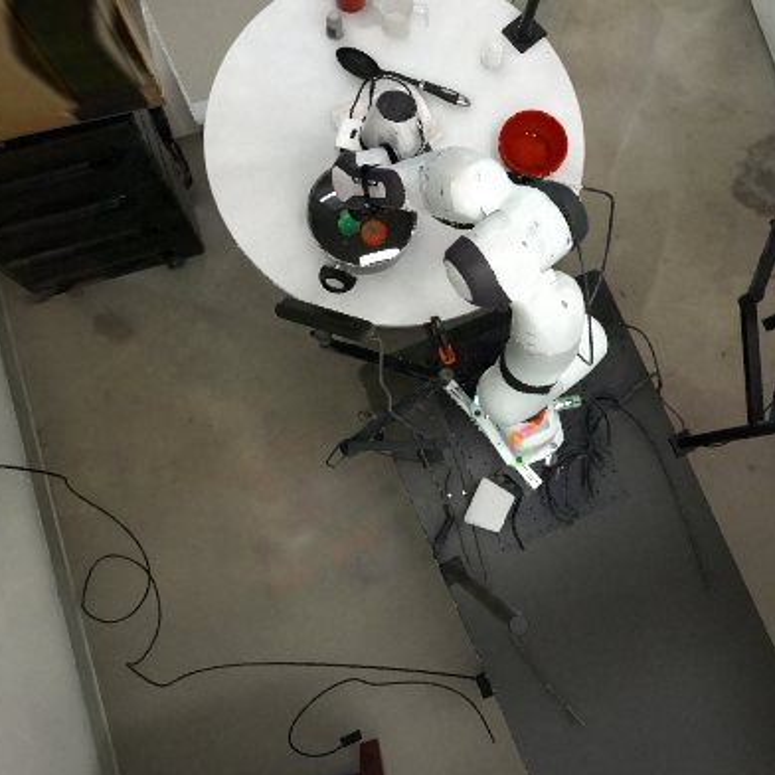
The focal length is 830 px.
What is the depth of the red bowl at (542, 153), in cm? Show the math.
True span ≈ 16.1 cm
Edge pixels: (498, 142), (566, 142)
Apparent span = 566 − 498 = 68 px
Depth = focal length × true span / apparent span = 830 × 16.1 / 68 = 196.5 cm
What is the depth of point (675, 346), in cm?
272.4
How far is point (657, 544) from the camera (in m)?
1.814
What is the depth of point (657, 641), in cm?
178.8
